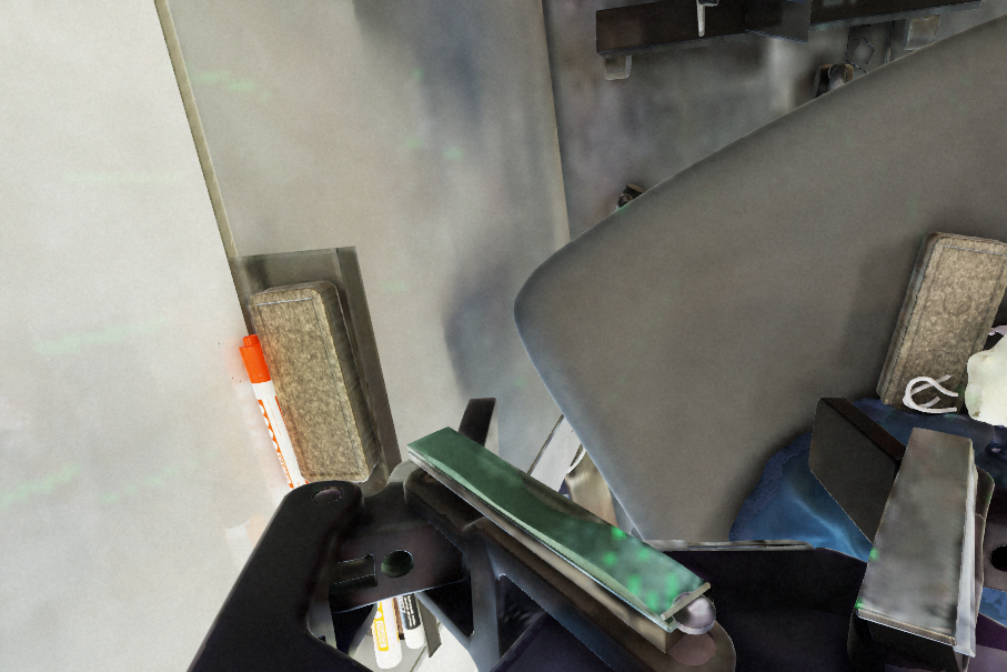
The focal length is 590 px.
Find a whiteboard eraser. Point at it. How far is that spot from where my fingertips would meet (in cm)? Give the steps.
Where the fingertips would meet: at (648, 410), depth ≈ 17.0 cm
Whiteboard eraser: at (320, 441), depth ≈ 37.2 cm
Ahead = object depth - fingertip depth = 37.2 - 17.0 = 20.2 cm
Right of the fingertips ≈ -17.9 cm
Down from the fingertips ≈ 3.9 cm
Total distance = sqrt(ahead^2 + right^2 + down^2) = sqrt(20.2^2 + (-17.9)^2 + 3.9^2) = 27.3 cm
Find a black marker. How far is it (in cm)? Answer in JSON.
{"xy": [406, 605], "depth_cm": 41.3}
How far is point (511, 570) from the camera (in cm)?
8.5
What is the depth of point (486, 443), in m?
0.130
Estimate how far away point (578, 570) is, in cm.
7.7
